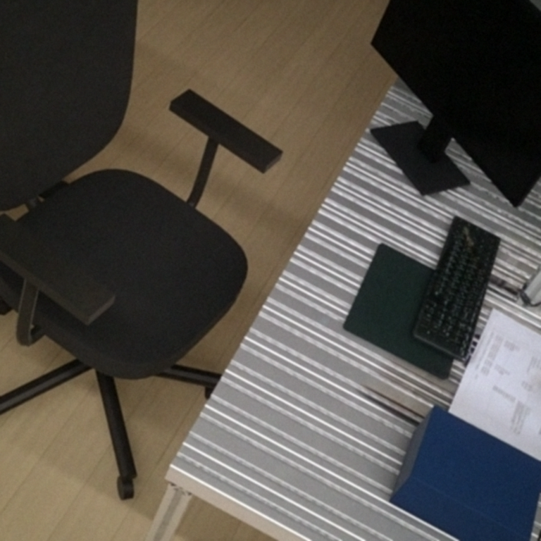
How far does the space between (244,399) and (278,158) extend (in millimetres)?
696

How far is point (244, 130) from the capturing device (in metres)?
2.003

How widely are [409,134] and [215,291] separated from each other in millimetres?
565

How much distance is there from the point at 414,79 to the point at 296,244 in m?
0.946

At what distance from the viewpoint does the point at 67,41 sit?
5.644 feet

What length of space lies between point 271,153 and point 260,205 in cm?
92.2

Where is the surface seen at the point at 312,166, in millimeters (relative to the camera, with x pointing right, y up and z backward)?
(142, 353, -3102)

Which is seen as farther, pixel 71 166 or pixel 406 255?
pixel 71 166

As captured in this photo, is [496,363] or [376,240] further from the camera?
[376,240]

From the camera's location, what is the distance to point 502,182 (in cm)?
183.7

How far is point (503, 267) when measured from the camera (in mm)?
1876

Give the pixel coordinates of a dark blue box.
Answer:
(494, 503)

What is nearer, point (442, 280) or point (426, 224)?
point (442, 280)

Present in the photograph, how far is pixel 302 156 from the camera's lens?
3121 mm

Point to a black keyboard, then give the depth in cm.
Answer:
(452, 289), 175.9 cm

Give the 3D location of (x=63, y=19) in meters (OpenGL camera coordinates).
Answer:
(-0.380, 0.461, -1.675)

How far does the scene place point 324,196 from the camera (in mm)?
3020

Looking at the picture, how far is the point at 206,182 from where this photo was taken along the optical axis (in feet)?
6.983

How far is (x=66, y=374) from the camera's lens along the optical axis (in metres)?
2.148
